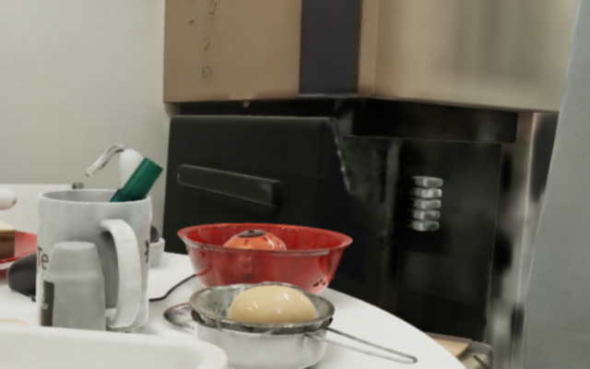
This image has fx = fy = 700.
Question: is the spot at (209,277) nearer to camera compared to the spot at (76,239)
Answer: No

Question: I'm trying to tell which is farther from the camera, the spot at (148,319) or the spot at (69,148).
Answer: The spot at (69,148)

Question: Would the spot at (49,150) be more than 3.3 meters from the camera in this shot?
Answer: No

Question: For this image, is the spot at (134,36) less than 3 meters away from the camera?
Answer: Yes

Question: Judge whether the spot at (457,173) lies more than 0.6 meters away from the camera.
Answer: Yes

